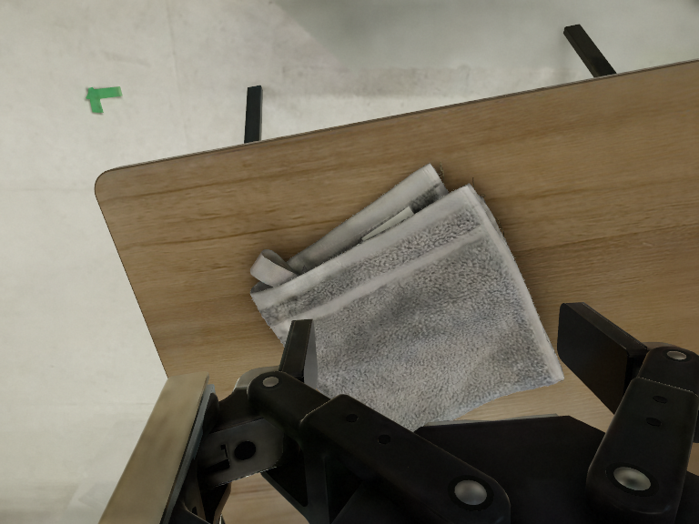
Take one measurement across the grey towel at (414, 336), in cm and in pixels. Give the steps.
Physical span ≈ 17.5 cm
Endpoints: (352, 216), (456, 417)
Span in the image = √((456 − 352)² + (417 − 216)²) = 226 px
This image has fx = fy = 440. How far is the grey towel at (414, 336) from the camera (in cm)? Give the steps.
Depth = focal length × physical span ÷ span in the image = 440 × 17.5 ÷ 226 = 34.1 cm
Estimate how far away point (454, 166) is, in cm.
29.6
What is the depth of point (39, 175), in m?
1.00
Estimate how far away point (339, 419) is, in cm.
8.7
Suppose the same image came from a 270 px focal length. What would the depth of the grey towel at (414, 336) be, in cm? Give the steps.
Depth = focal length × physical span ÷ span in the image = 270 × 17.5 ÷ 226 = 20.9 cm
